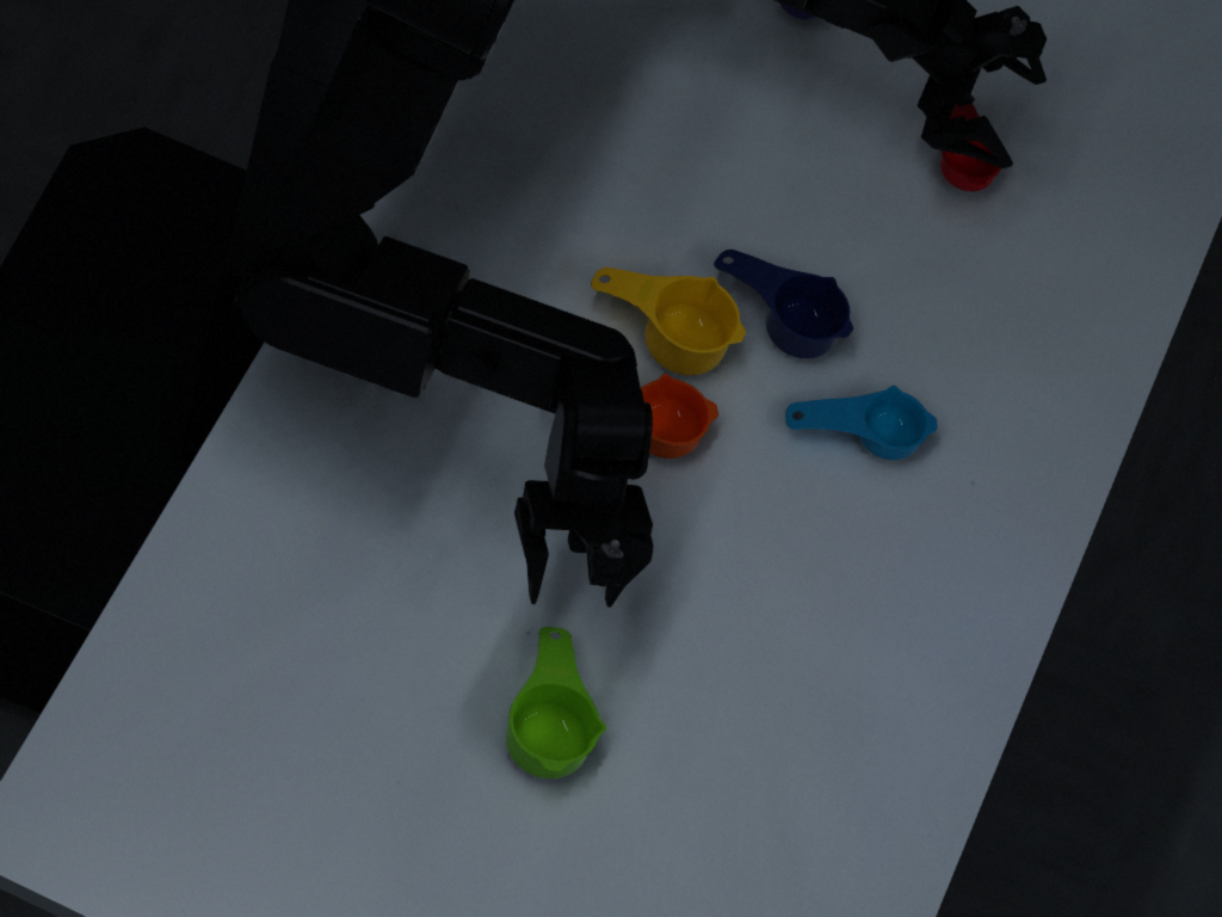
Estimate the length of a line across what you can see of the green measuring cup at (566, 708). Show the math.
Actual span ~ 7.7 cm
Edge pixels: (519, 691), (603, 722)
Span in the image = sqrt((603 - 519)**2 + (722 - 691)**2) = 90 px
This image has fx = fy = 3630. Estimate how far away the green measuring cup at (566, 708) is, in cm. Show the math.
Distance = focal length * actual span / span in the image = 3630 * 7.7 / 90 = 310.6 cm
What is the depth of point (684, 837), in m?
3.123
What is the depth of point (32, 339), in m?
3.821
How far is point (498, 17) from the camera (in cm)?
278.9
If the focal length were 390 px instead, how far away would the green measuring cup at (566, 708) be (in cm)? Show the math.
Distance = focal length * actual span / span in the image = 390 * 7.7 / 90 = 33.4 cm
